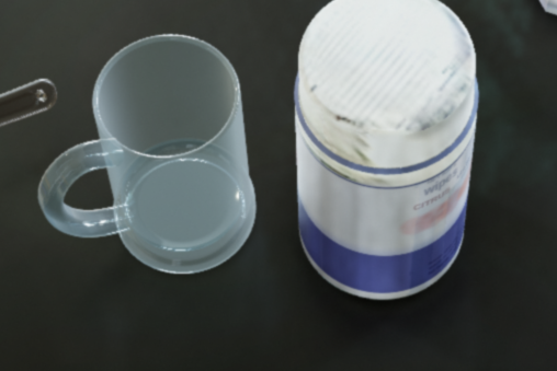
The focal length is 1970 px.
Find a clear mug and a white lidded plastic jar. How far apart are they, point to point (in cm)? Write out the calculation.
Clear mug: at (201, 148), depth ≈ 116.5 cm
White lidded plastic jar: at (371, 107), depth ≈ 111.0 cm
Gap across the image ≈ 10.3 cm
Depth gap = 116.5 − 111.0 = 5.5 cm
Straight-line distance = √(gap across the image² + depth gap²) = √(10.3² + 5.5²) = 11.7 cm
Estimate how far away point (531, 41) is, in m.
1.383
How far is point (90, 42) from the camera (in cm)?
138.7
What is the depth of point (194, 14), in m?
1.399
